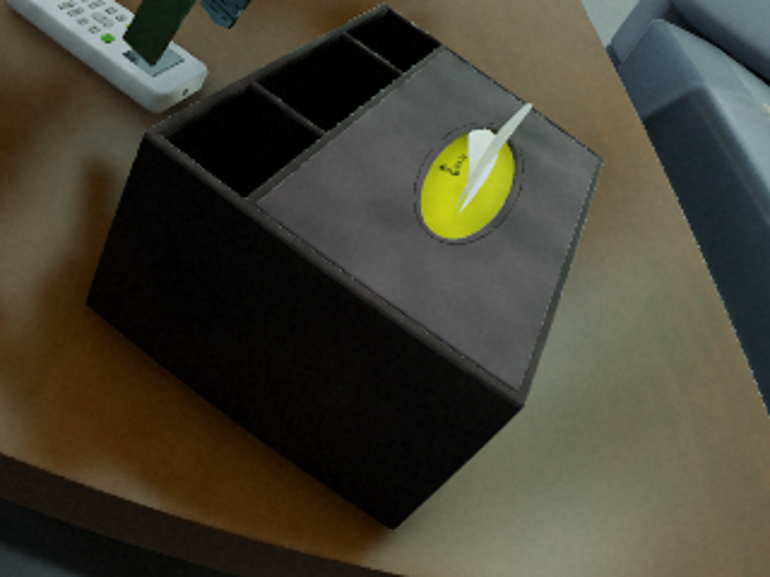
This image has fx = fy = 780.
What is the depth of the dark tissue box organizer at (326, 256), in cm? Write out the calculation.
Physical size ≈ 16.3 cm
Opposite edges: (175, 115), (536, 373)
Apparent size = √((536 − 175)² + (373 − 115)²) = 444 px
Distance from the camera = focal length × physical size ÷ apparent size = 780 × 16.3 ÷ 444 = 28.6 cm
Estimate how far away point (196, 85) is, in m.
0.45
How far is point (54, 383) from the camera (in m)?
0.27
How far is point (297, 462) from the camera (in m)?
0.30
